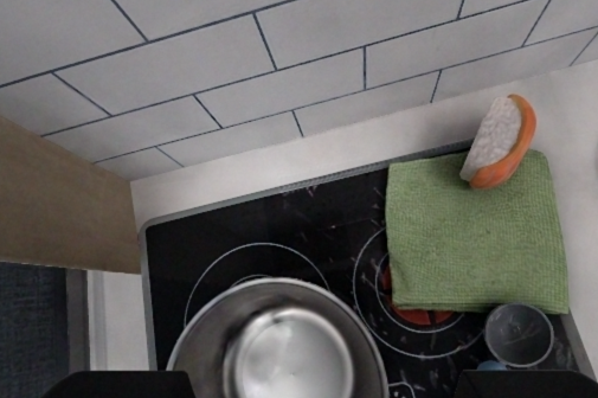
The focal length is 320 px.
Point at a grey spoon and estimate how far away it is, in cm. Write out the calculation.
Position in the image: (526, 327)
Edges: (515, 302), (515, 366)
Size in the image = 366 - 302 = 64 px
Real size ≈ 3.6 cm
Depth = focal length × real size / size in the image = 320 × 3.6 / 64 = 18.0 cm
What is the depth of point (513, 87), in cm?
23.5
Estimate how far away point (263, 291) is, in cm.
19.6
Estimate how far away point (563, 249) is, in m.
0.198
